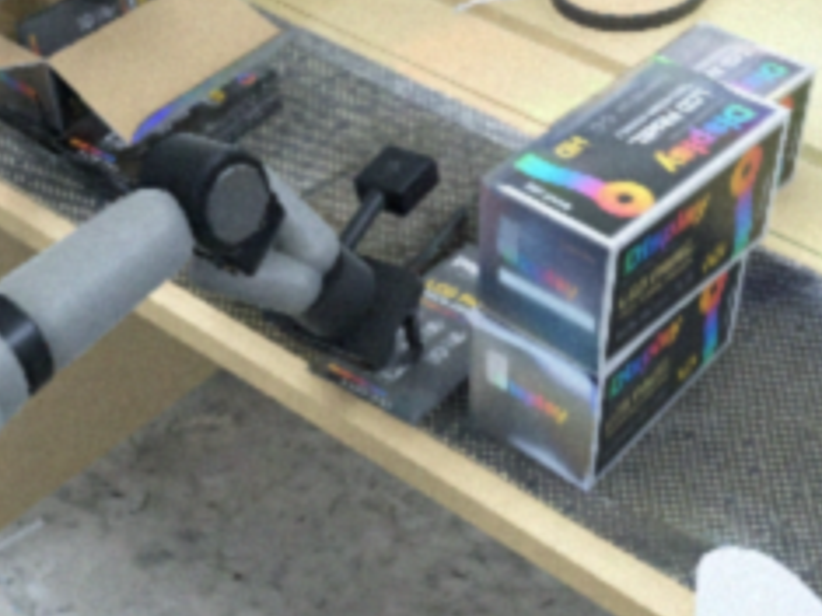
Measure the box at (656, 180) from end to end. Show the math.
True span ~ 21.6 cm
Edges: (490, 317), (758, 97)
Apparent span = sqrt((758 - 490)**2 + (317 - 97)**2) = 347 px
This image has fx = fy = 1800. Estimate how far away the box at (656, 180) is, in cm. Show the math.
Distance from the camera = focal length * true span / apparent span = 1800 * 21.6 / 347 = 112.0 cm
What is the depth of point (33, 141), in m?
1.520
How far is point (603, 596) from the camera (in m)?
1.163
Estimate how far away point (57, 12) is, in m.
1.450
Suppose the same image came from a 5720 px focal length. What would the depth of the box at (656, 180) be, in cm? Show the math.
Distance from the camera = focal length * true span / apparent span = 5720 * 21.6 / 347 = 356.1 cm
